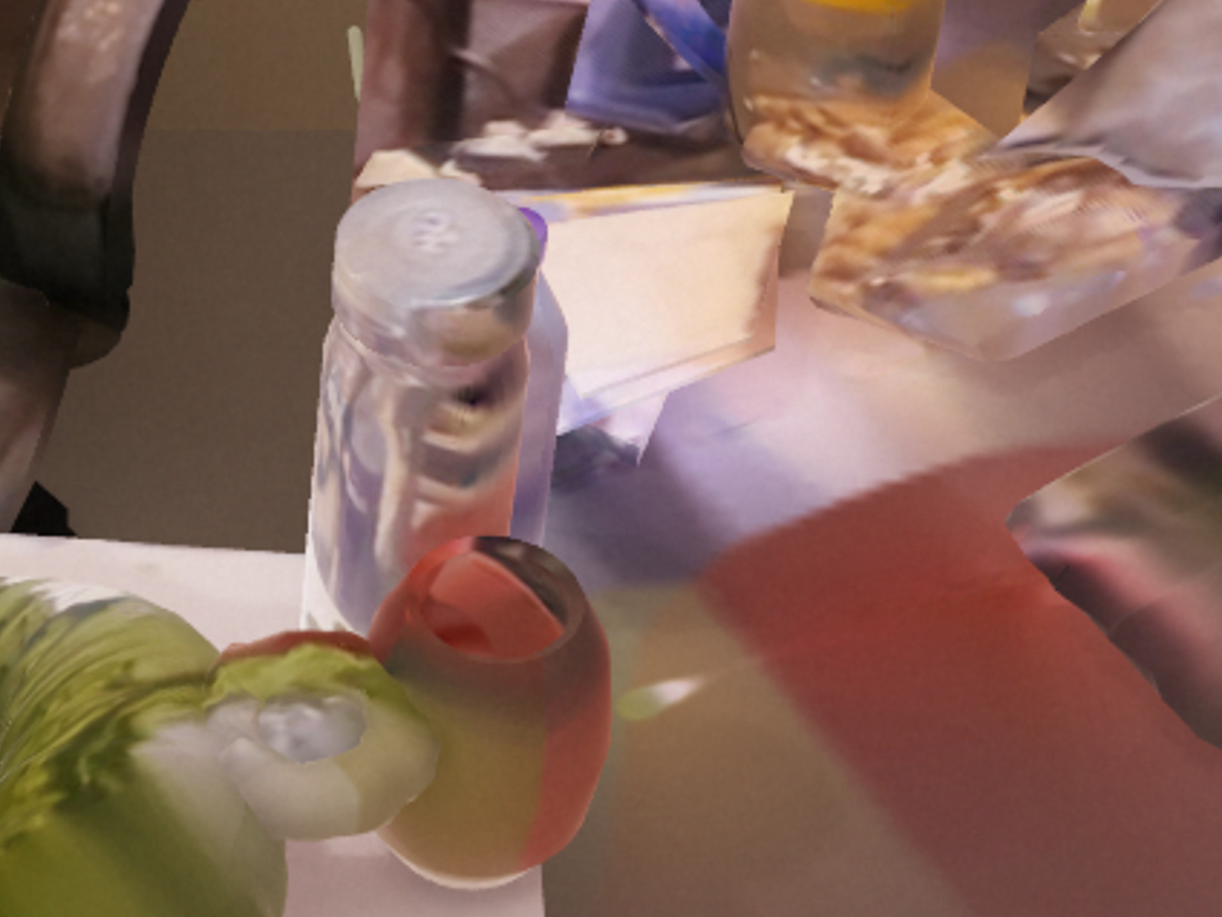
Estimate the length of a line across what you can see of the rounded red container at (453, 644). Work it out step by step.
Real span ≈ 14.5 cm
Opposite edges: (483, 536), (499, 884)
Span in pixels = sqrt((499 - 483)^2 + (884 - 536)^2) = 348 px
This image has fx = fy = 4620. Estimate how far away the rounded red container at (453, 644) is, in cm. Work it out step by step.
Depth = focal length * real span / span in pixels = 4620 * 14.5 / 348 = 192.5 cm
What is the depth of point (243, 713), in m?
1.84
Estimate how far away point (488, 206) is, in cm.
187.6
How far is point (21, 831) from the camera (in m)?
1.79
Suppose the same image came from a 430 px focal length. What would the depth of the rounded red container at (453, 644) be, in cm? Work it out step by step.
Depth = focal length * real span / span in pixels = 430 * 14.5 / 348 = 17.9 cm
